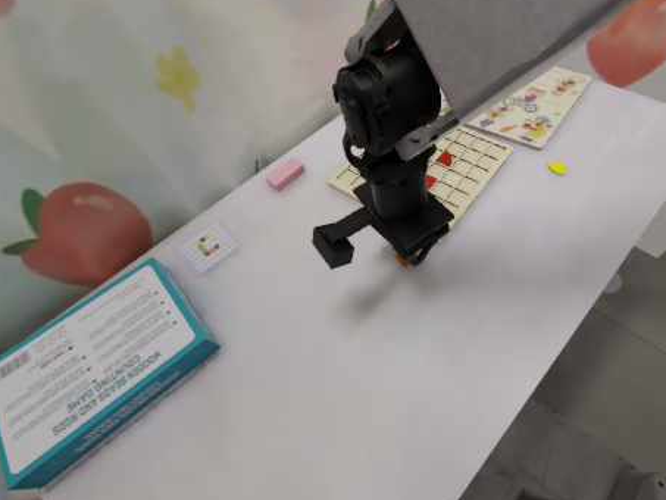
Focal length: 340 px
- How far away does the puzzle board at (562, 103) sit from the point where this was shot? Reply in plain English.
- The estimated depth of the puzzle board at (562, 103) from the camera is 53.0 cm.
- How far away does the teal game box at (86, 399) sit from the point where this was shot? Reply in plain English.
- The estimated depth of the teal game box at (86, 399) from the camera is 42.0 cm.
- How far away does the white pattern card at (196, 250) sit from the point where this was shot? Reply in plain English.
- The estimated depth of the white pattern card at (196, 250) from the camera is 54.8 cm.
- How far away does the surface at (75, 441) sit from the point where this was shot? Reply in plain English.
- The estimated depth of the surface at (75, 441) from the camera is 40.1 cm.
- How far away does the surface at (549, 34) sit from the point where this was shot? Reply in plain English.
- The estimated depth of the surface at (549, 34) from the camera is 16.9 cm.
